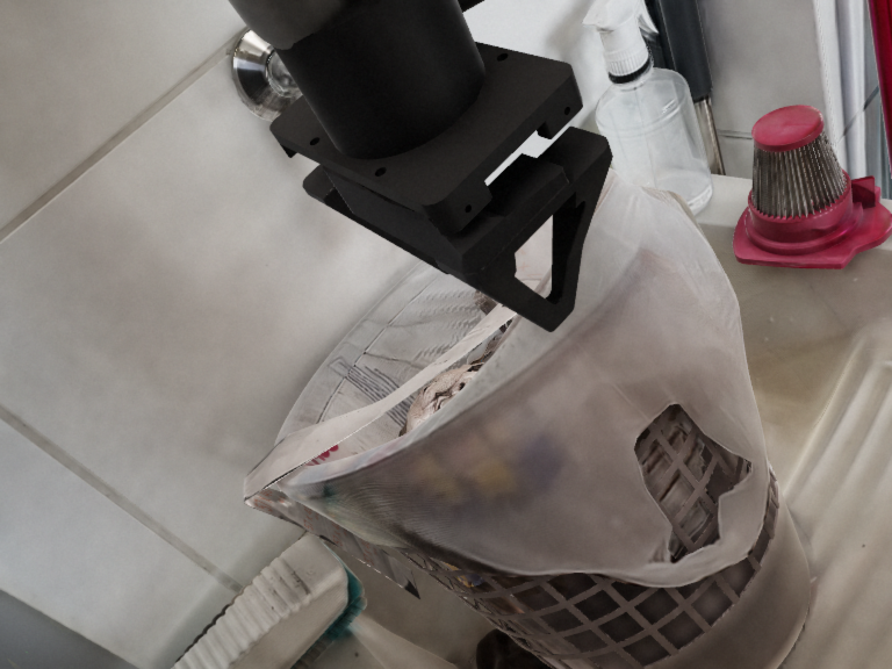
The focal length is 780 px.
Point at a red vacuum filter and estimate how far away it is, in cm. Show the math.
Pixel: (781, 227)
Edge pixels: (810, 268), (820, 111)
Size in pixels = sqrt((820 - 810)^2 + (268 - 111)^2) = 157 px
Actual size ≈ 11.4 cm
Depth = focal length * actual size / size in pixels = 780 * 11.4 / 157 = 56.6 cm
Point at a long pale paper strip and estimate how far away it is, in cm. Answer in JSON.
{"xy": [288, 447], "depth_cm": 44.4}
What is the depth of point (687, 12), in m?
0.64
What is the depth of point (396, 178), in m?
0.24
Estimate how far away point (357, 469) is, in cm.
36.3
